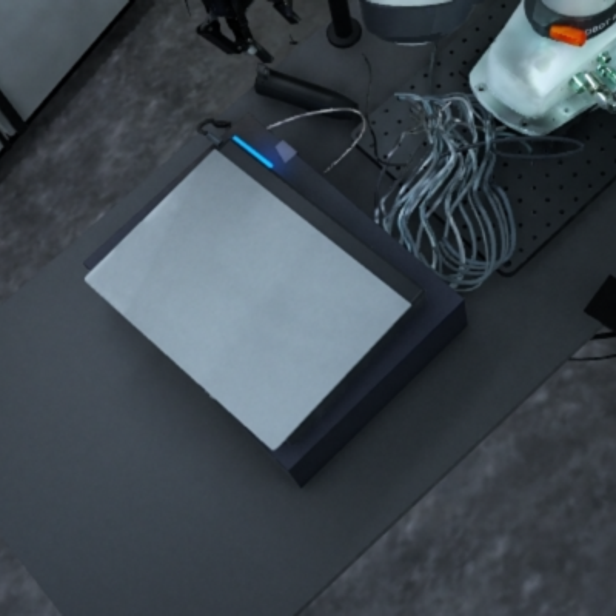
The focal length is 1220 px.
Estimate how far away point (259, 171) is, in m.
1.550
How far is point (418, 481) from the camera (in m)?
1.505
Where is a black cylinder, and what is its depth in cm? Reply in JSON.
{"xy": [273, 90], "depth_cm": 171.0}
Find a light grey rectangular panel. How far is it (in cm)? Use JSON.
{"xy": [324, 314], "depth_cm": 145.9}
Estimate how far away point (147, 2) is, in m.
3.034
